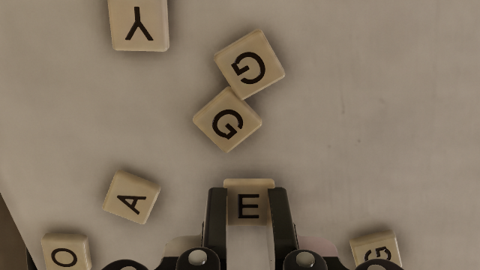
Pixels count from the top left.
Prompt: 0.03 m of clearance, enough for the tile at (137, 196)? Yes or no?
Response: yes

